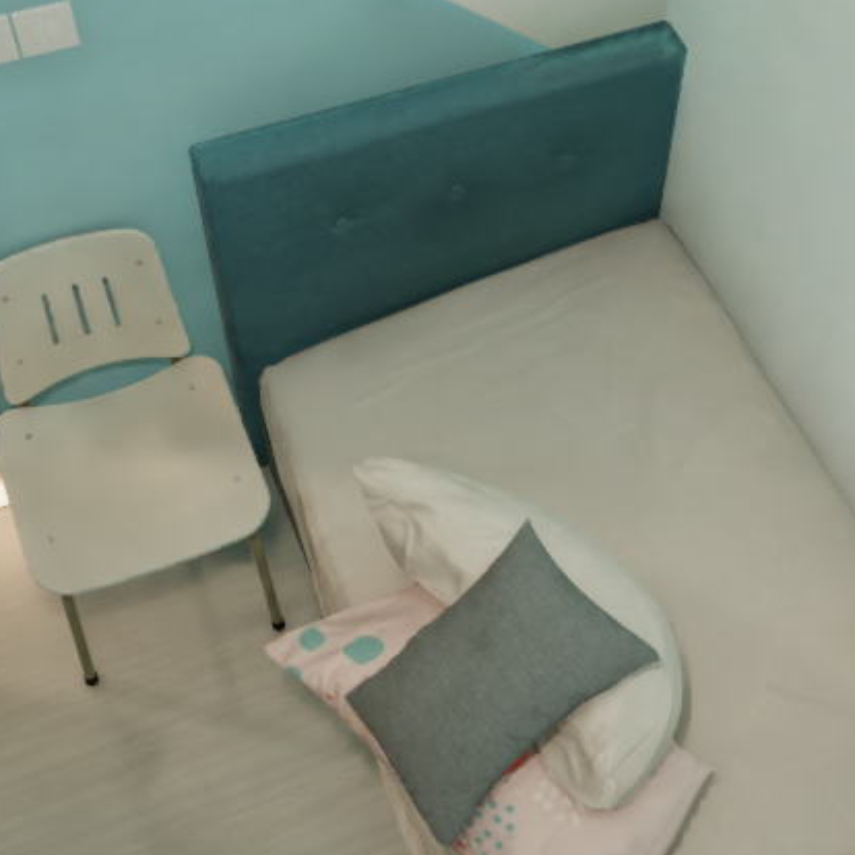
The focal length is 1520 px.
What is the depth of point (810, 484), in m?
2.824
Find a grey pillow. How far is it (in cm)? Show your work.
Location: (517, 663)
Endpoints: (398, 778), (586, 596)
Apparent size = √((586 - 398)² + (778 - 596)²) = 262 px
Physical size ≈ 39.7 cm
Depth = focal length × physical size / apparent size = 1520 × 39.7 / 262 = 230.3 cm
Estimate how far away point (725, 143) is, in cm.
284.4
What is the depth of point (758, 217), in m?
2.811
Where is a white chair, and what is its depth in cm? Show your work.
Location: (118, 500)
Endpoints: (4, 483), (239, 414)
Apparent size = √((239 - 4)² + (483 - 414)²) = 245 px
Physical size ≈ 42.8 cm
Depth = focal length × physical size / apparent size = 1520 × 42.8 / 245 = 265.5 cm
